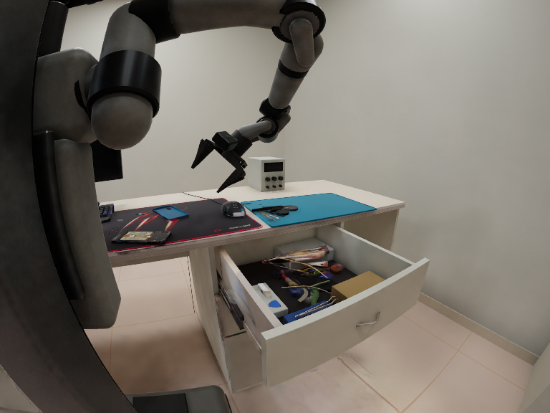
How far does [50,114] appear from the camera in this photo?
7.36 inches

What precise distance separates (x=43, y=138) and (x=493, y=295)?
1.757m

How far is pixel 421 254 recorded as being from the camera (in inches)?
53.88

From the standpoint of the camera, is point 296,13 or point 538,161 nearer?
point 296,13

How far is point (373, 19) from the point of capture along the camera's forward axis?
1338mm

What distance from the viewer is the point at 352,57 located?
5.339 feet

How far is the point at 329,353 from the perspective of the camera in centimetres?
41.2

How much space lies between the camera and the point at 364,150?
5.675ft

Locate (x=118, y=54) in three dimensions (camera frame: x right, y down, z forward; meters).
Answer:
(-0.180, -0.174, 0.197)

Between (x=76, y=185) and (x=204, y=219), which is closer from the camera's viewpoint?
(x=76, y=185)

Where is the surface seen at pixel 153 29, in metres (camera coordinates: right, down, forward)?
(-0.171, -0.249, 0.244)

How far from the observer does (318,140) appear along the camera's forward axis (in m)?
2.209

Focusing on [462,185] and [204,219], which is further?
[462,185]

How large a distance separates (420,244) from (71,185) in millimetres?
1690

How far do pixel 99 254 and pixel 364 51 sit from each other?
2.005 metres

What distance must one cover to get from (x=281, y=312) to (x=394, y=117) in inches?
57.79

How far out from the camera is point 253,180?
121.3 cm

